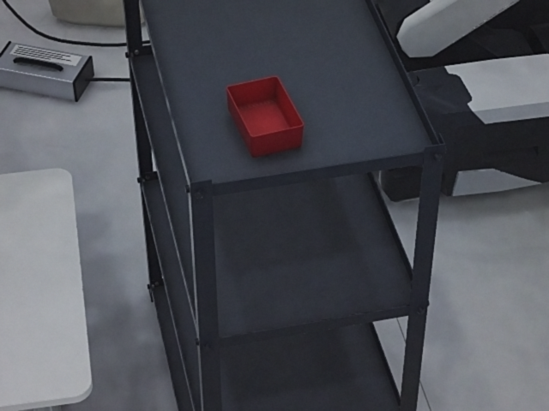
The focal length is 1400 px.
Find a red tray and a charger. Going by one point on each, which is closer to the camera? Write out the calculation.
Red tray: at (277, 130), depth ≈ 214.6 cm
Charger: at (15, 67), depth ≈ 386.3 cm
Compare the depths: 214.6 < 386.3
Closer: red tray
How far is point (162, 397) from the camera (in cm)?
310.5
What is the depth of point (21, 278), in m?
2.567
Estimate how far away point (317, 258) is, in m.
2.429
